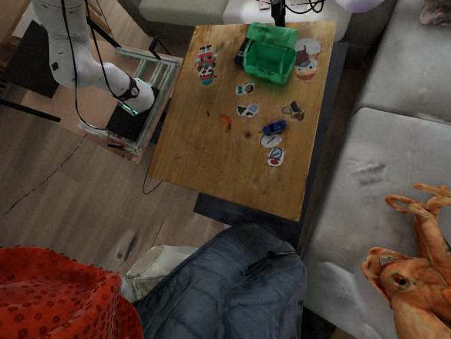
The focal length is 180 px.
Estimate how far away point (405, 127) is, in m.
0.885
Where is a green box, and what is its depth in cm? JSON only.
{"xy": [271, 68], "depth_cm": 58.2}
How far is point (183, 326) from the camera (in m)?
0.248
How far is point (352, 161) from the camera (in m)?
0.921
